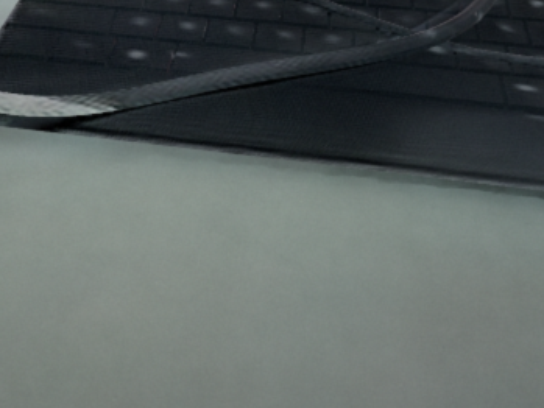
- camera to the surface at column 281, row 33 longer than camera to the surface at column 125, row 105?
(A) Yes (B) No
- A
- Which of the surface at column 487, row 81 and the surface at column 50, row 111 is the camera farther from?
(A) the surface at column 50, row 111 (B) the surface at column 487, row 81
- B
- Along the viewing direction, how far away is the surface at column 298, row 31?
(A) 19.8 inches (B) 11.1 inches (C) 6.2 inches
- B
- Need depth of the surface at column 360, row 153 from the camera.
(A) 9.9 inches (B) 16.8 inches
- A
